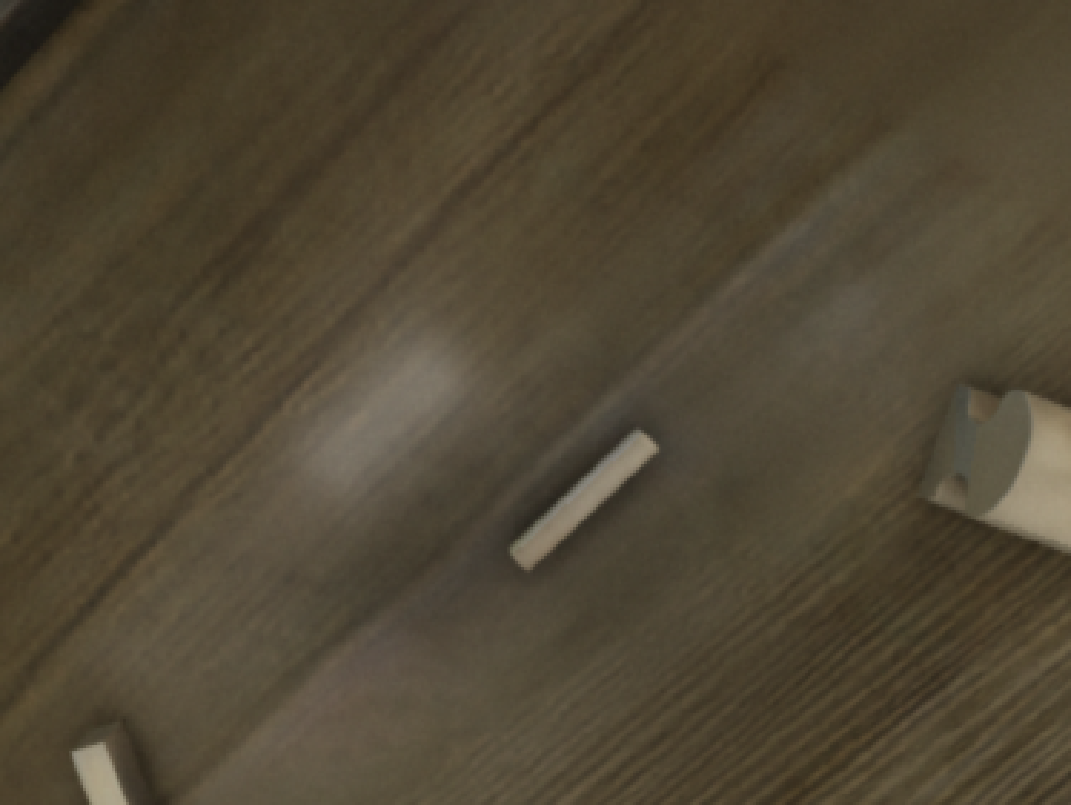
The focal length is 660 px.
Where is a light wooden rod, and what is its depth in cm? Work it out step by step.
Pixel: (525, 548)
Endpoints: (516, 561), (647, 438)
Size in the image = √((647 - 516)² + (561 - 438)²) = 180 px
Actual size ≈ 4.8 cm
Depth = focal length · actual size / size in the image = 660 · 4.8 / 180 = 17.6 cm
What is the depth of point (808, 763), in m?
0.188
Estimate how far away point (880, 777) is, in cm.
18.8
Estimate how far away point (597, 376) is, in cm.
17.8
